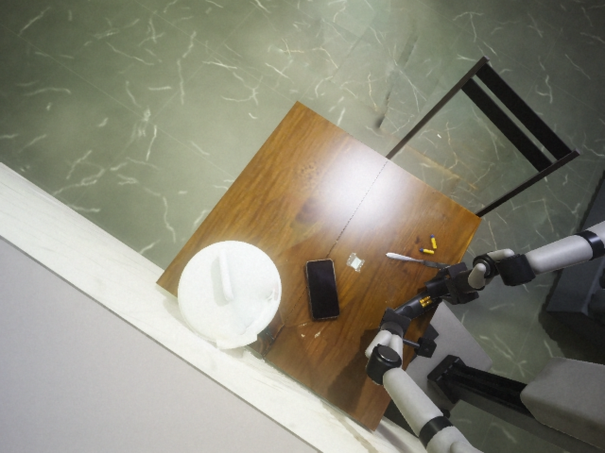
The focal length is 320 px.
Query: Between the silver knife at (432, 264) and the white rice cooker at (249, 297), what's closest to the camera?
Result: The white rice cooker.
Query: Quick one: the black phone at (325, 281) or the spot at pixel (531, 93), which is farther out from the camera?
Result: The spot at pixel (531, 93).
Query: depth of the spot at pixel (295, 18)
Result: 2105 millimeters.
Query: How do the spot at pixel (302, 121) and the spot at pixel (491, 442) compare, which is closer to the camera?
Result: The spot at pixel (302, 121).
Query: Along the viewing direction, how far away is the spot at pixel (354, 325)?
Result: 941 millimeters.
